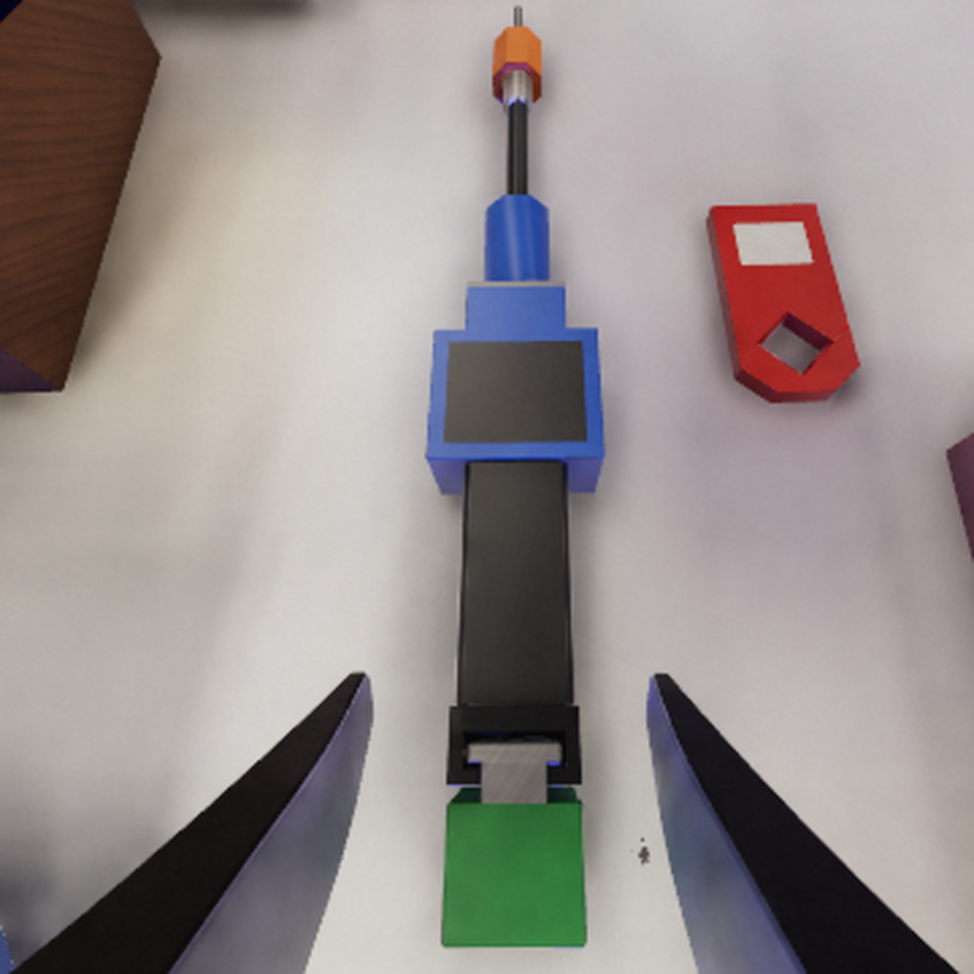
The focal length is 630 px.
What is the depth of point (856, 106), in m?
0.231
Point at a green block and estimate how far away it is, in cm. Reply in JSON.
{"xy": [534, 834], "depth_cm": 11.7}
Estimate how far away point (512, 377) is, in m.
0.156
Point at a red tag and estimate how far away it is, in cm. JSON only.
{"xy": [794, 285], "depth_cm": 19.0}
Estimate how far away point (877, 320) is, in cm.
19.3
